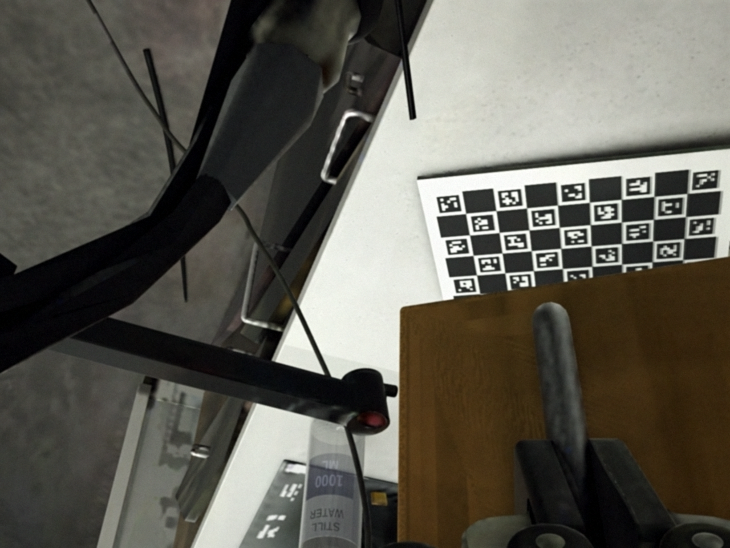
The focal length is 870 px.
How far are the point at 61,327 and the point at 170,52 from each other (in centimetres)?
175.9

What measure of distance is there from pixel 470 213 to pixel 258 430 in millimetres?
482

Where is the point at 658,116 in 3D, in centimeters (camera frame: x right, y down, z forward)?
(26.5, -14.2, 78.7)

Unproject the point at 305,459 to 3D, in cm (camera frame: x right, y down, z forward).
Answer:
(-8.4, 26.1, 122.5)

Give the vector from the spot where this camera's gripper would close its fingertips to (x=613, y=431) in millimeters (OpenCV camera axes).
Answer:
(18, -5, 32)

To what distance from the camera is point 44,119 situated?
1883mm

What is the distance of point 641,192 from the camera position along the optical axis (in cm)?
82.6

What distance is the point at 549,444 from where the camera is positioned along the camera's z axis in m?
0.160

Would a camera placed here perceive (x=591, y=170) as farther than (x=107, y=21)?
No

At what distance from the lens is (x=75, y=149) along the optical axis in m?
1.941

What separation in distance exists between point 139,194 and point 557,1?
4.879 ft

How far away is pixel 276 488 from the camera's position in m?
1.278

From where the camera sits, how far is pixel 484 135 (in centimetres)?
80.9

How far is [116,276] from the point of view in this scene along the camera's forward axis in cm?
9.6

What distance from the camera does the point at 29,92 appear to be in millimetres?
1834

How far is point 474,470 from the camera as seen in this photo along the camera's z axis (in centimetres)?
20.0

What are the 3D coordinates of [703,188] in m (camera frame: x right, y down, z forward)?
(0.317, -0.080, 0.815)

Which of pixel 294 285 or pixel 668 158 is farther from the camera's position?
pixel 294 285

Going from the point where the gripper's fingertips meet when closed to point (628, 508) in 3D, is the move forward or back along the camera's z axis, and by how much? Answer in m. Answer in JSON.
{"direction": "back", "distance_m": 0.032}

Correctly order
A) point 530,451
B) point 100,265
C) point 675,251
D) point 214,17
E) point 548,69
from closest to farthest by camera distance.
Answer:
point 100,265
point 530,451
point 548,69
point 675,251
point 214,17

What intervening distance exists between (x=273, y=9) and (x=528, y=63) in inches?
26.14

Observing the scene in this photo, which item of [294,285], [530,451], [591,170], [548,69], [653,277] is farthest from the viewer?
[294,285]

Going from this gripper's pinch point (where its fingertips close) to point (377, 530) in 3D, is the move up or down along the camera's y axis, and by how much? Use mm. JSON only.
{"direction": "down", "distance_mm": 358}

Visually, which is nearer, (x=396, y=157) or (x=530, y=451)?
(x=530, y=451)

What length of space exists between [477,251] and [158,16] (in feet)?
3.474

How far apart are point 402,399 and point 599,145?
25.48 inches

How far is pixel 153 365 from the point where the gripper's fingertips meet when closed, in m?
0.445
